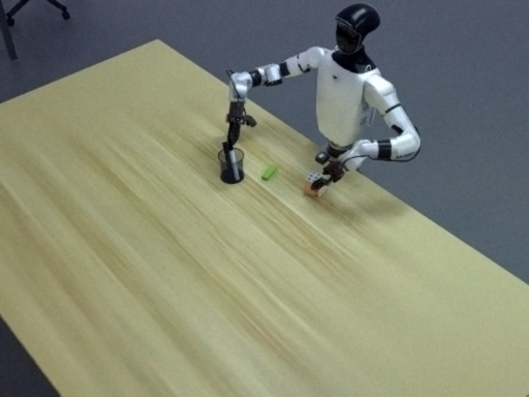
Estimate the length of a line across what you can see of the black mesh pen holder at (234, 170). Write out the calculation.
Physical size ≈ 7.5 cm
Opposite edges: (220, 166), (242, 165)
Size in pixels = √((242 − 220)² + (166 − 165)²) = 22 px
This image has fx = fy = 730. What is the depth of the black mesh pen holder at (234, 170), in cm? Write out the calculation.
Distance from the camera = focal length × physical size / size in pixels = 730 × 7.5 / 22 = 248.9 cm
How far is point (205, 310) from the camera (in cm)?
206.7
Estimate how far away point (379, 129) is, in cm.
398.8
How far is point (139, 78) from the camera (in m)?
2.967
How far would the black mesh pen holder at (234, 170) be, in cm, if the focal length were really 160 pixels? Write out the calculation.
Distance from the camera = focal length × physical size / size in pixels = 160 × 7.5 / 22 = 54.5 cm
